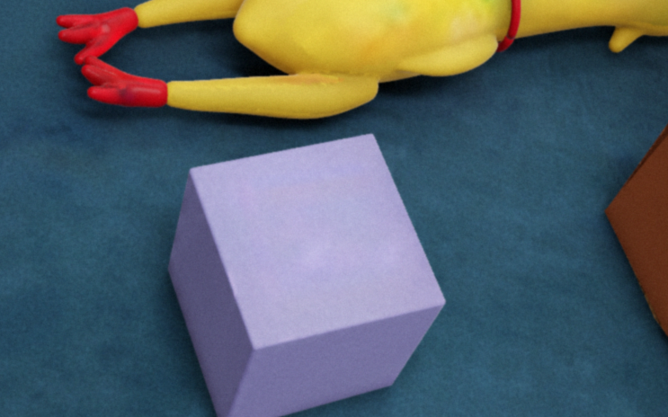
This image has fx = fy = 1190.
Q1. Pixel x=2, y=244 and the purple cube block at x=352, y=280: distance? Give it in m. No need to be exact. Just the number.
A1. 0.14

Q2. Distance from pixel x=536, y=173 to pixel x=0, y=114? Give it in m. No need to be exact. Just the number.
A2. 0.24

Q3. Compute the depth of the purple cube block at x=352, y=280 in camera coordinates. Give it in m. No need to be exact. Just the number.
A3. 0.41

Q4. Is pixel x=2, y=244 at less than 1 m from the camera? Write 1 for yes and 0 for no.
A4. 1

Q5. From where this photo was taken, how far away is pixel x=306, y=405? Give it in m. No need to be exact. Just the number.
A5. 0.45

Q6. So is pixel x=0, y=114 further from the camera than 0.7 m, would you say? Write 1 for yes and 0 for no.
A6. 0

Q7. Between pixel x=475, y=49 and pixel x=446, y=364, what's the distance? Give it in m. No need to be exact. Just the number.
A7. 0.14

